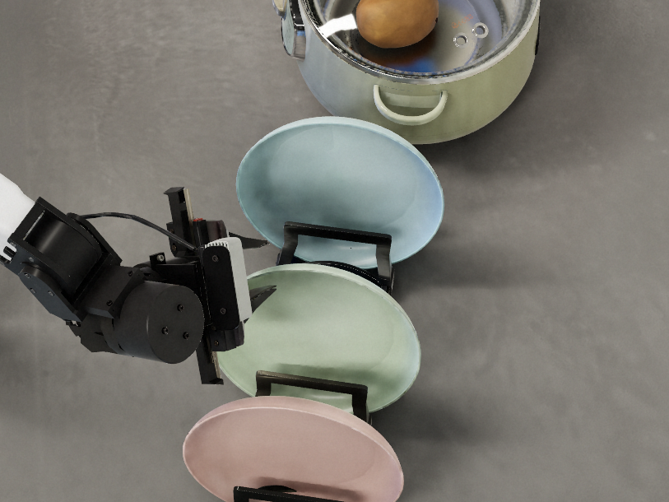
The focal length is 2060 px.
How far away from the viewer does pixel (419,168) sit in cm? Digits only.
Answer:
193
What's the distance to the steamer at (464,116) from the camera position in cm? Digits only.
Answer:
203
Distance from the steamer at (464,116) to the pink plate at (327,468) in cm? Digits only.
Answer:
40
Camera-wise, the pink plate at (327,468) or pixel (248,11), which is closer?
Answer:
pink plate at (327,468)
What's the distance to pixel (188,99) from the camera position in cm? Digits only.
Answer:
211
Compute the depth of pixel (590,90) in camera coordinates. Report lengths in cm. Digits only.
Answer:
212
